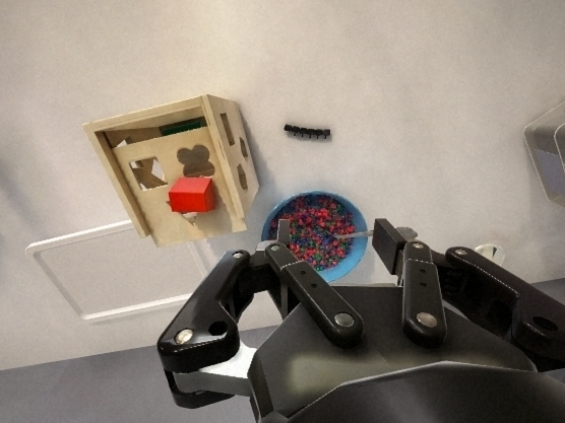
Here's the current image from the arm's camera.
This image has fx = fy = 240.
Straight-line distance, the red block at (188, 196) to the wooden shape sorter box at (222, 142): 7.0 cm.
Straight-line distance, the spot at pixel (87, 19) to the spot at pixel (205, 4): 16.5 cm.
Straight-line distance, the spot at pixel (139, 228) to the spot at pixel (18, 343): 60.8 cm.
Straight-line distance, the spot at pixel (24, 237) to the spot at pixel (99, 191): 19.5 cm.
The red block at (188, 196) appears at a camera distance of 27.1 cm.
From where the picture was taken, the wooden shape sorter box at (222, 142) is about 26.8 cm away.
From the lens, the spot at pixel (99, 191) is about 44.5 cm away.
